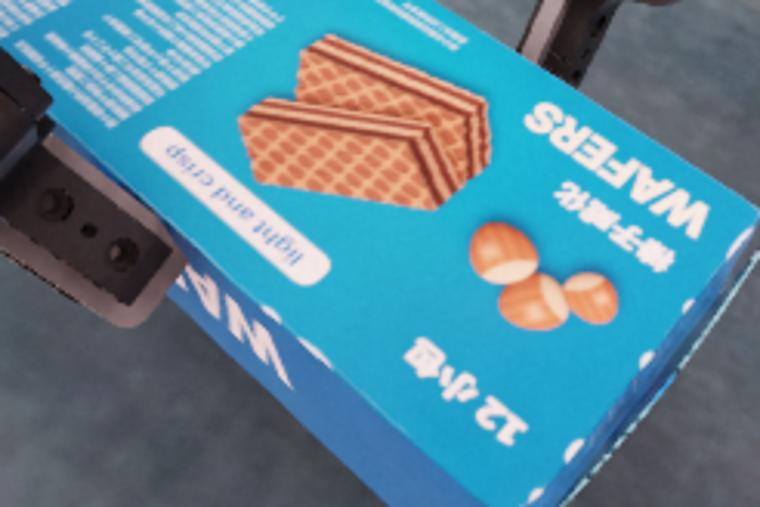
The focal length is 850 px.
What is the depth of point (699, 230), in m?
0.182
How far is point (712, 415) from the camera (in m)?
0.285
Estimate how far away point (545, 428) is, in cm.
15.1
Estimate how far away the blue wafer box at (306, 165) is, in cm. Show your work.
Actual span ≈ 9.8 cm
Edges: (179, 303), (450, 12)
Span in pixels = √((450 − 179)² + (303 − 12)²) = 398 px
Depth = focal length × actual span ÷ span in pixels = 850 × 9.8 ÷ 398 = 20.9 cm
